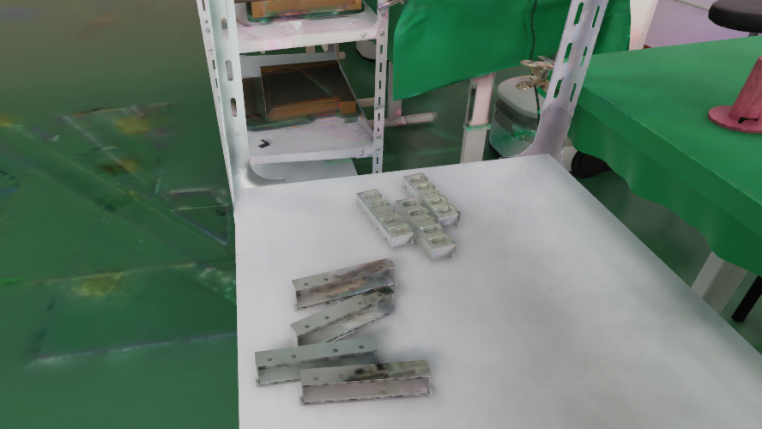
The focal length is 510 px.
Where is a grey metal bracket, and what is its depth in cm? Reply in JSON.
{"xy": [380, 378], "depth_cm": 44.3}
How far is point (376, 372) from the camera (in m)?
0.45
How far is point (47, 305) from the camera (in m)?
1.69
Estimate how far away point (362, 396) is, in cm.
46.0
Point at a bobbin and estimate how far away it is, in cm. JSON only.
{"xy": [758, 93], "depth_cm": 56.4}
